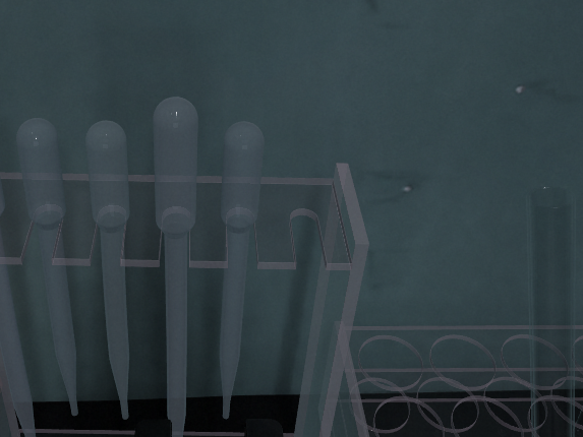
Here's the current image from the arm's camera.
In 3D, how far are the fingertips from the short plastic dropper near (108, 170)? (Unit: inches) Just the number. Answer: 4.0
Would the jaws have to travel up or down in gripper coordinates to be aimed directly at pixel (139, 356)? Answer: down
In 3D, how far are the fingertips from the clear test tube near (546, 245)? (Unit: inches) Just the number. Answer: 7.1
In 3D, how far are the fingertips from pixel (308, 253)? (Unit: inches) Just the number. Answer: 7.5
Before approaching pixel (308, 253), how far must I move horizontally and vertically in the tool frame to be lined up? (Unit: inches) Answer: right by 2.1, down by 1.5
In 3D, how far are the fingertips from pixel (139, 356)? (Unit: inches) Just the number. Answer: 9.1
